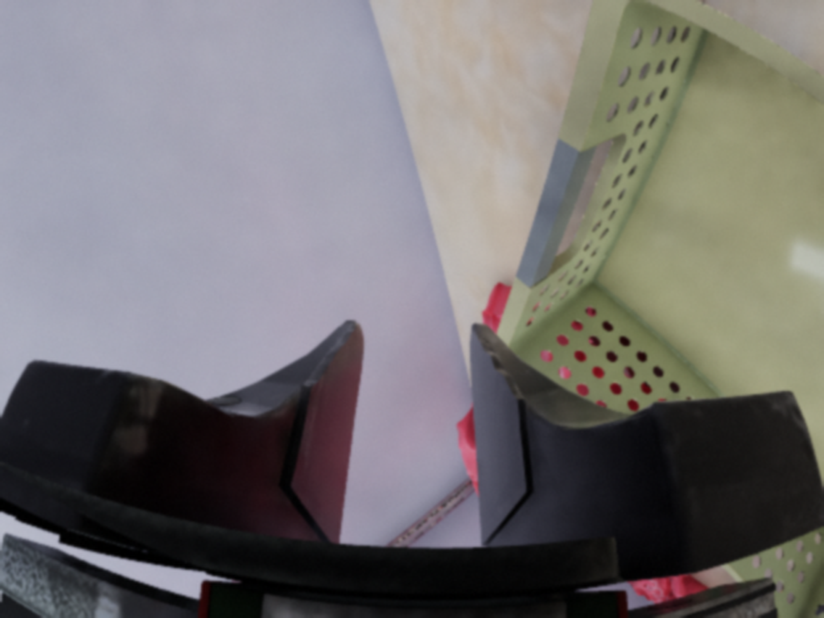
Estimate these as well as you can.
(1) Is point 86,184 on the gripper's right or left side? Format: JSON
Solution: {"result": "left"}
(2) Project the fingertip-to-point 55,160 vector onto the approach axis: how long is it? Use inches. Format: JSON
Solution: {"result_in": 4.5}
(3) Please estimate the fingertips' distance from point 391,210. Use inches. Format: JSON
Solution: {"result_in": 10.5}
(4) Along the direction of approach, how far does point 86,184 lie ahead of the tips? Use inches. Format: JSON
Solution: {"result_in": 4.5}
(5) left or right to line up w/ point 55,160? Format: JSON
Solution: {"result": "left"}
